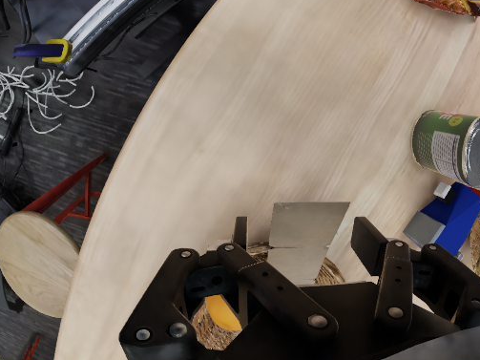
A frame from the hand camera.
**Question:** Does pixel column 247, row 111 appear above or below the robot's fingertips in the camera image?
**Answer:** Pixel column 247, row 111 appears above the robot's fingertips in the camera image.

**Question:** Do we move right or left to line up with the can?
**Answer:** Right!

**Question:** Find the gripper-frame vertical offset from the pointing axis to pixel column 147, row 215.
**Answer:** Shift 1.4 cm down.

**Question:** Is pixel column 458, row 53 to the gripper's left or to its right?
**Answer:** From what I can see, right.

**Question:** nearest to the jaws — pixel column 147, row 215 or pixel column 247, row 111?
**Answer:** Pixel column 247, row 111.

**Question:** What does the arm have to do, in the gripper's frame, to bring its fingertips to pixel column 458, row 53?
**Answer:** The gripper should go 21.3 cm right, 16.3 cm up and 10.6 cm forward.

